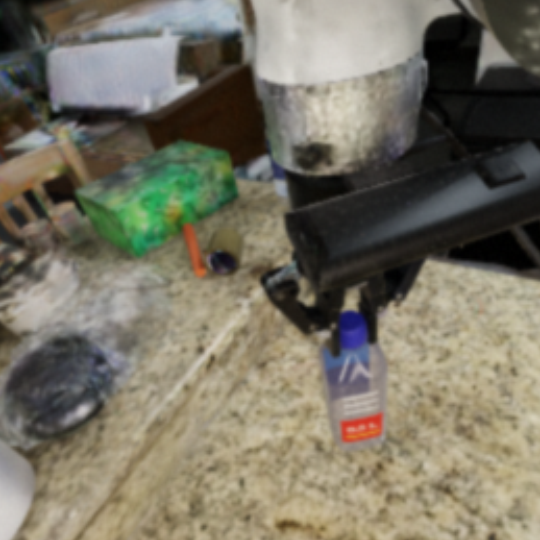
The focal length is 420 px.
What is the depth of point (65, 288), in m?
0.62
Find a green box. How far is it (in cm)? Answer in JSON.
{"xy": [151, 194], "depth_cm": 66.6}
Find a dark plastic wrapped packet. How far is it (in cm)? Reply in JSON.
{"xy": [48, 380], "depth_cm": 49.0}
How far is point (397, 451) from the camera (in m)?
0.52
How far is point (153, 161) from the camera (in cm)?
75.1
